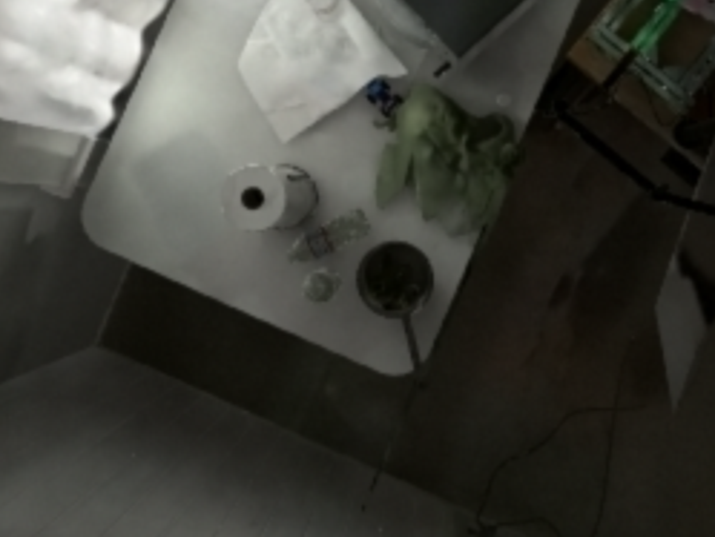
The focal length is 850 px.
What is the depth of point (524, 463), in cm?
247.1
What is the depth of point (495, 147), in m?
1.75
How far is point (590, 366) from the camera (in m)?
2.48
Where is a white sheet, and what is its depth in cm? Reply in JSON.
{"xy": [300, 93], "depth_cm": 178.9}
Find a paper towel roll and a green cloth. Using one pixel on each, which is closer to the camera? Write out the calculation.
Paper towel roll: pixel (236, 196), depth ≈ 150.4 cm
Green cloth: pixel (432, 124), depth ≈ 173.0 cm
Comparison: 150.4 < 173.0
Closer to the camera: paper towel roll
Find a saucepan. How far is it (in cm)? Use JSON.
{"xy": [400, 257], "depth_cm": 177.1}
